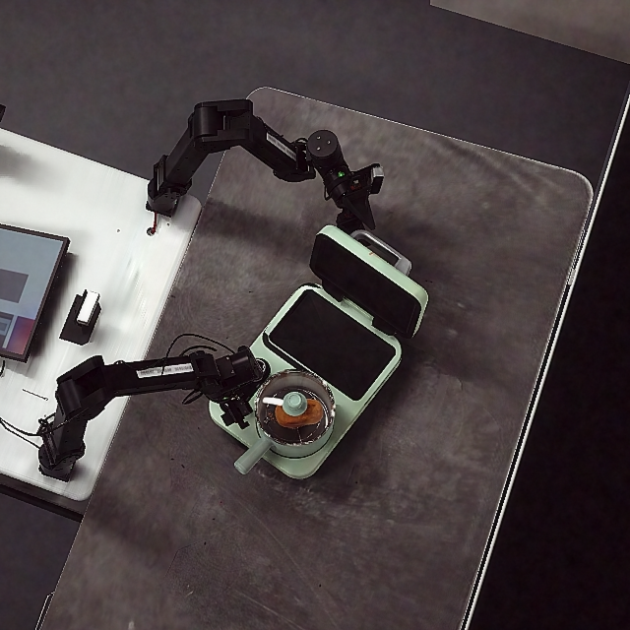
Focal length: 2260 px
measured depth of the green small pot at (244, 469) = 4.4m
measured depth of the point at (204, 334) = 4.6m
measured depth of the clear lid at (295, 394) = 4.4m
measured depth of the point at (462, 490) = 4.5m
measured depth of the point at (107, 287) = 4.7m
